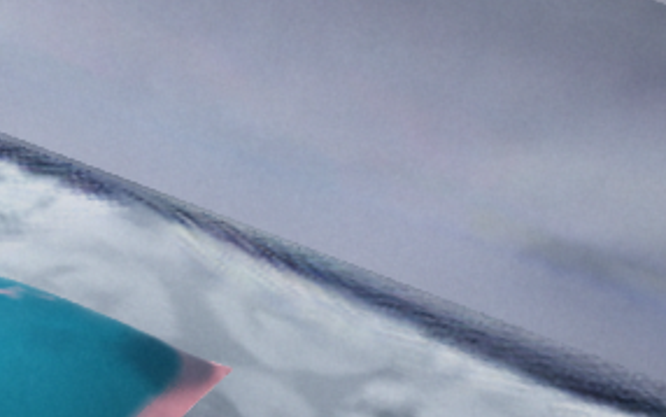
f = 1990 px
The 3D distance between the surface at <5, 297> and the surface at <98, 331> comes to 1.3 cm.
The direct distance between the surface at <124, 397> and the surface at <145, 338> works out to 1.2 cm.
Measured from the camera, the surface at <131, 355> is 25.2 cm away.
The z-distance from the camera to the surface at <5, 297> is 25.4 cm.
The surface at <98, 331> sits 25.3 cm from the camera.
